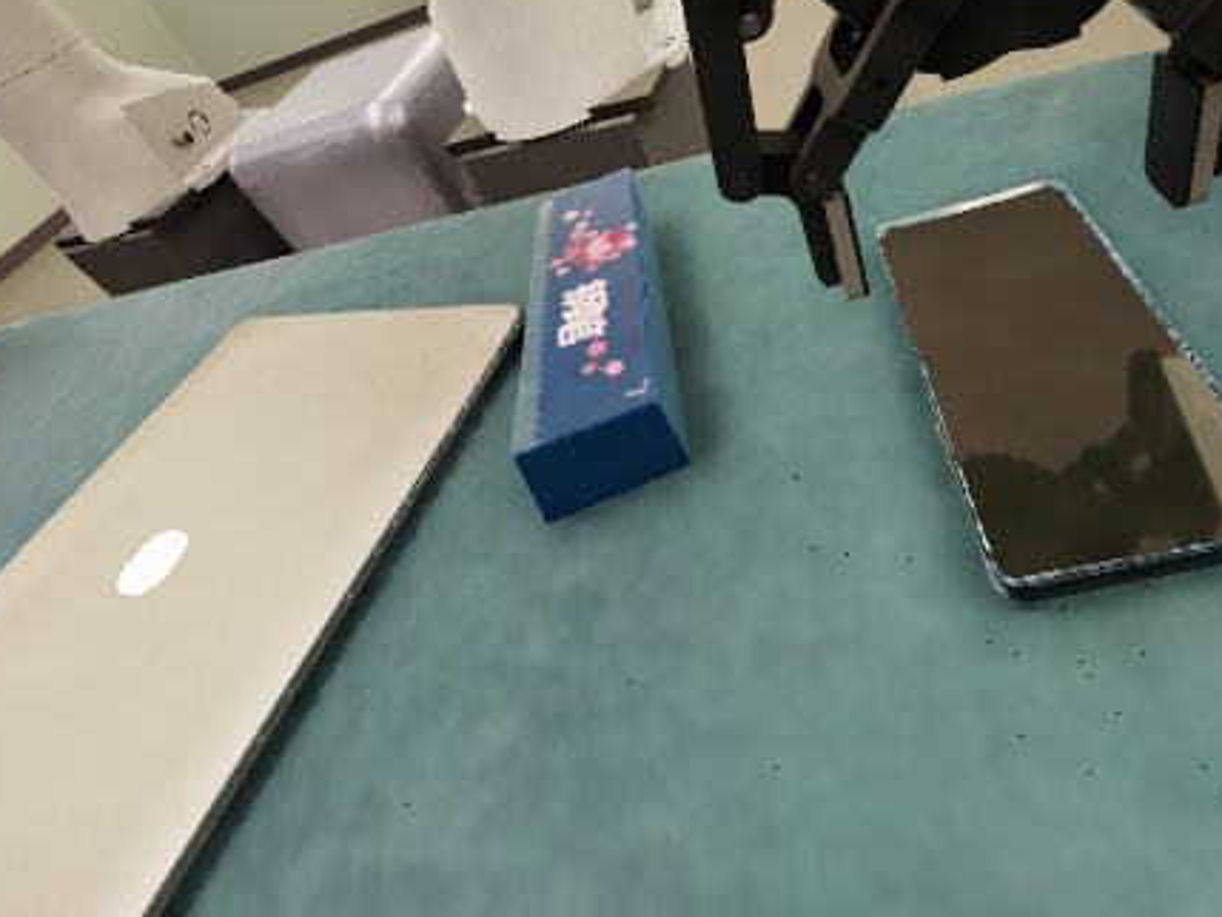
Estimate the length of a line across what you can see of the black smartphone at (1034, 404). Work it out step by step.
True size ≈ 7.5 cm
Opposite edges: (937, 437), (1193, 352)
Size in the image = √((1193 − 937)² + (437 − 352)²) = 270 px
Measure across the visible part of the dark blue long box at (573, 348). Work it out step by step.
True size ≈ 5.8 cm
Opposite edges: (521, 357), (668, 332)
Size in the image = √((668 − 521)² + (357 − 332)²) = 149 px
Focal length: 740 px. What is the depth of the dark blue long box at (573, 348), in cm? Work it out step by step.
Distance from the camera = focal length × true size ÷ size in the image = 740 × 5.8 ÷ 149 = 28.8 cm
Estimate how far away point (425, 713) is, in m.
0.23
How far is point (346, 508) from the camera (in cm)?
29.2
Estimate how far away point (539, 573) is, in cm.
25.2
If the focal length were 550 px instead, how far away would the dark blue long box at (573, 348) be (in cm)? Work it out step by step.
Distance from the camera = focal length × true size ÷ size in the image = 550 × 5.8 ÷ 149 = 21.4 cm
